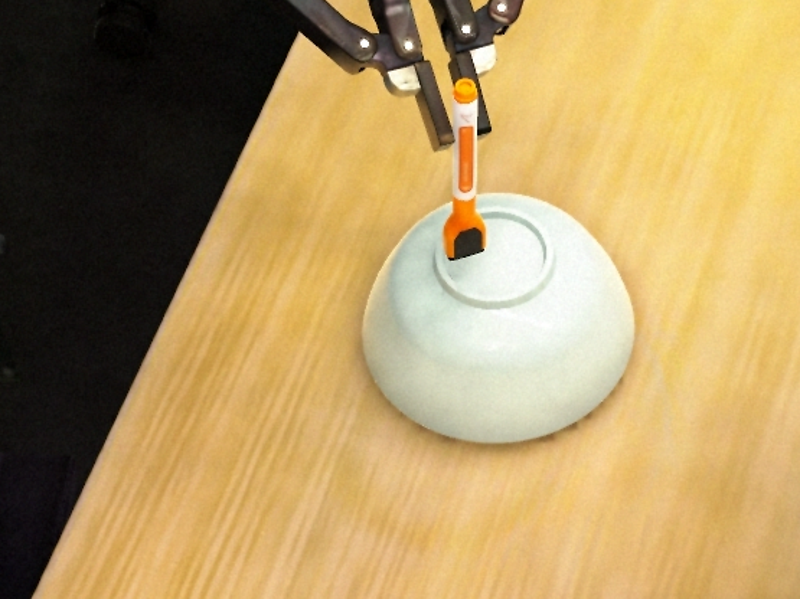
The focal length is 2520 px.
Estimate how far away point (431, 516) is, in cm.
115.0
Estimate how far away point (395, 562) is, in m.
1.136
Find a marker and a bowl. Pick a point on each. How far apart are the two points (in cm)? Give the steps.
Marker: at (460, 94), depth ≈ 104.4 cm
Bowl: at (470, 340), depth ≈ 114.6 cm
Offset across the image ≈ 11.1 cm
Depth offset = 114.6 - 104.4 = 10.2 cm
Distance = √(offset across the image² + depth offset²) = √(11.1² + 10.2²) = 15.1 cm
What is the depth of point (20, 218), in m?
2.199
